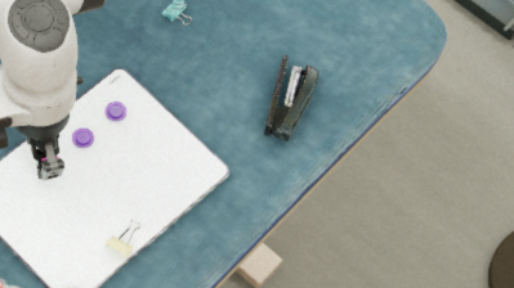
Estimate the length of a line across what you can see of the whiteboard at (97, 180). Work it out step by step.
Physical span ~ 29.7 cm
Opposite edges: (13, 253), (173, 115)
Apparent span = sqrt((173 - 13)**2 + (253 - 115)**2) = 211 px
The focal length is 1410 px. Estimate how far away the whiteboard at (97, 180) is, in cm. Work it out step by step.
Distance = focal length * physical span / apparent span = 1410 * 29.7 / 211 = 198.5 cm
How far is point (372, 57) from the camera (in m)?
2.02
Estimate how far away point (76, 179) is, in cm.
189.8
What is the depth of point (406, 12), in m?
2.06
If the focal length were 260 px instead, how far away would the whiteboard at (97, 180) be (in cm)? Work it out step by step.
Distance = focal length * physical span / apparent span = 260 * 29.7 / 211 = 36.6 cm
